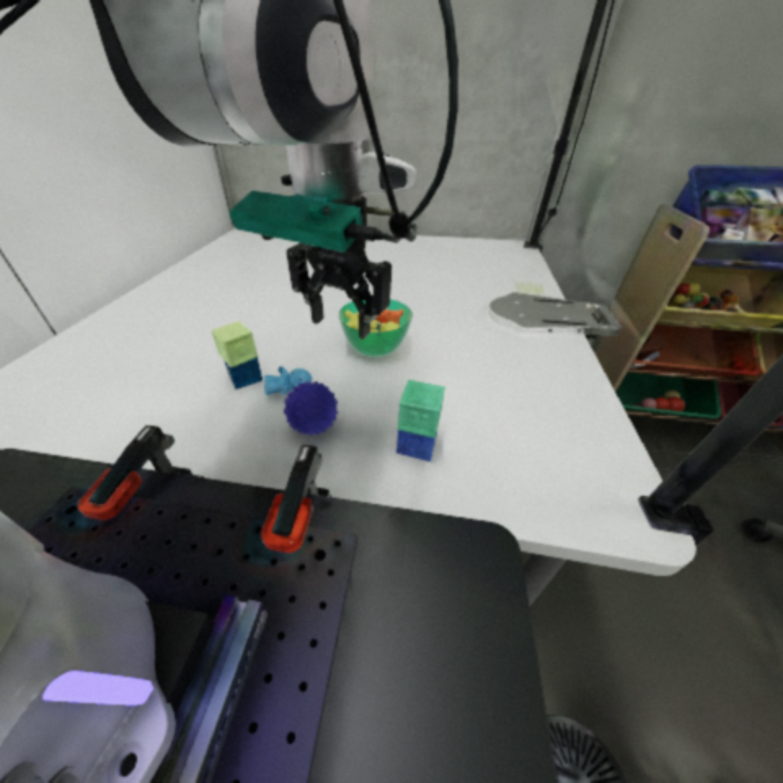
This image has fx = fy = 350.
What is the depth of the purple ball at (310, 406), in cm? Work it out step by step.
Actual span ~ 8.2 cm
Edge pixels: (310, 381), (310, 435)
Apparent span = 435 - 381 = 54 px
Distance from the camera = focal length * actual span / apparent span = 350 * 8.2 / 54 = 53.1 cm
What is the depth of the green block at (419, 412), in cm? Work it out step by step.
Actual span ~ 7.3 cm
Edge pixels: (415, 433), (425, 383)
Apparent span = sqrt((425 - 415)**2 + (433 - 383)**2) = 51 px
Distance from the camera = focal length * actual span / apparent span = 350 * 7.3 / 51 = 50.1 cm
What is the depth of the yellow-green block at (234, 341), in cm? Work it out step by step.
Actual span ~ 7.5 cm
Edge pixels: (229, 324), (242, 363)
Apparent span = sqrt((242 - 229)**2 + (363 - 324)**2) = 41 px
Distance from the camera = focal length * actual span / apparent span = 350 * 7.5 / 41 = 64.0 cm
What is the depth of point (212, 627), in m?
0.244
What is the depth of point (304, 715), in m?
0.230
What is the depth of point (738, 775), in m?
0.781
